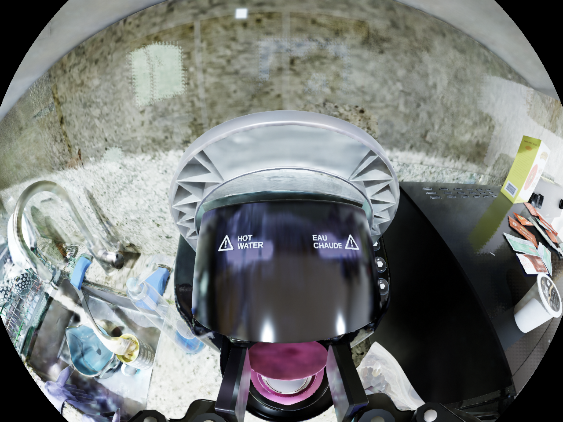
### What's the camera depth reading for the spot at [384, 218]?
4.5 in

### How far does the spot at [310, 160] lie from the point of view of this shot?
3.1 in

### In this image, is the black coffee maker @ [242, 267] over 4.3 in away from the camera? True or false?
false

